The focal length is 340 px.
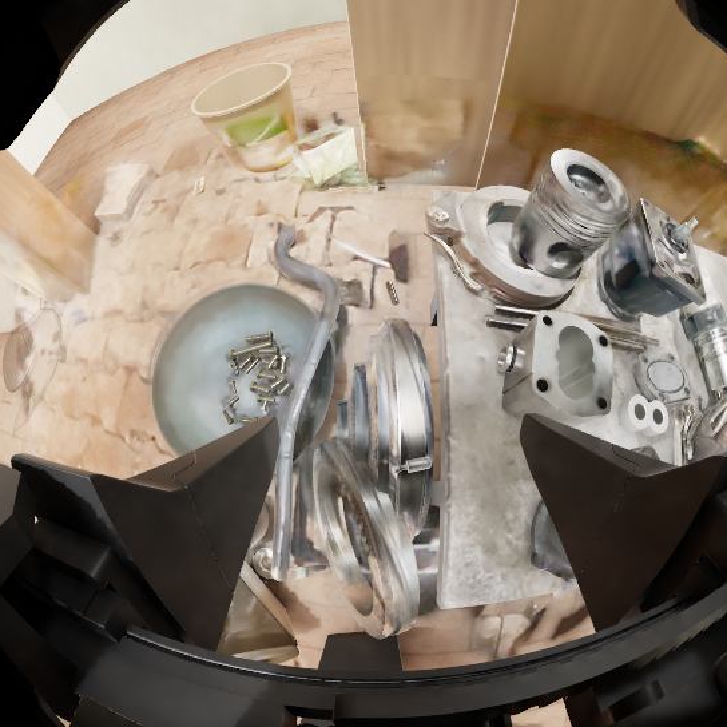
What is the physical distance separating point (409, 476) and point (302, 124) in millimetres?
1133

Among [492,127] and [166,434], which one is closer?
[492,127]

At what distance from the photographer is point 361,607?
1.360 ft

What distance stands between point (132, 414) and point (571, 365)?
91.6 centimetres

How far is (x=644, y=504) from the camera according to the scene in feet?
0.158

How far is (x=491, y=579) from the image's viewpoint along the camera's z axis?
265mm

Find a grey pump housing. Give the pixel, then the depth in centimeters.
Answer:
(579, 397), 27.8 centimeters

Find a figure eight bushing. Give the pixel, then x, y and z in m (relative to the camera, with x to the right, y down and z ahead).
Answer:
[644,417], at (0.326, 0.063, 0.295)

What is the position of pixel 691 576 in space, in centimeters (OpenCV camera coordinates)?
(6.0, 4.0, 3.2)

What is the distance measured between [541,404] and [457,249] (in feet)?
0.665

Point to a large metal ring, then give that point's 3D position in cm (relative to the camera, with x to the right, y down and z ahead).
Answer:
(400,575), at (3.6, 21.9, 30.2)

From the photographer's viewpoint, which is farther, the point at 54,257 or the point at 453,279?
the point at 54,257

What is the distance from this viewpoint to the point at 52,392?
2.576 feet

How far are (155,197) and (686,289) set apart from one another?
55.15 inches

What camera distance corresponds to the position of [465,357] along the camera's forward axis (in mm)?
342

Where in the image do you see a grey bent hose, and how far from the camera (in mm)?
[279, 245], 649 mm

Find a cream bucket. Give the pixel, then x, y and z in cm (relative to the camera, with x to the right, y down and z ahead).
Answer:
(235, 112), at (-31.8, -60.8, 62.9)

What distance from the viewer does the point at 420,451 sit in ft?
1.041

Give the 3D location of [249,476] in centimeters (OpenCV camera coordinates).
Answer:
(-3.1, 3.0, 8.4)

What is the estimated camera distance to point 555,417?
0.272m

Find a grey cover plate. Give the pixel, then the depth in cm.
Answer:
[671, 385], 30.9 cm

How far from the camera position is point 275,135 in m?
0.756

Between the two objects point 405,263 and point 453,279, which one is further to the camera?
point 405,263
